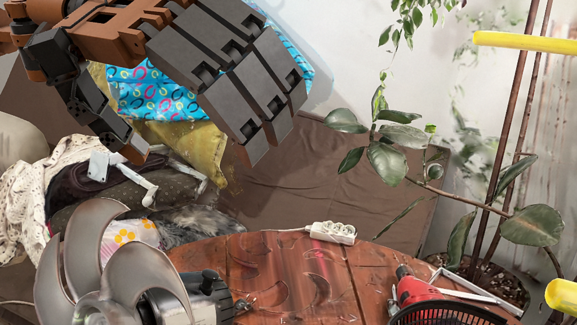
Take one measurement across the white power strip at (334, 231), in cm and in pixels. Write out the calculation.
Actual size ≈ 12.2 cm
Edges: (306, 226), (356, 236)
Apparent size = √((356 - 306)² + (236 - 226)²) = 51 px
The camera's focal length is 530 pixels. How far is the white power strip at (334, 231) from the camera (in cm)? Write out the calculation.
Depth = focal length × actual size / apparent size = 530 × 12.2 / 51 = 126.8 cm
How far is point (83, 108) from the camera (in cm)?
56.9
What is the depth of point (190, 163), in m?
1.804
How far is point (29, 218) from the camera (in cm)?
164.0
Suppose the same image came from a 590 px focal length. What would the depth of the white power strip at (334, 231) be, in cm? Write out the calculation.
Depth = focal length × actual size / apparent size = 590 × 12.2 / 51 = 141.1 cm
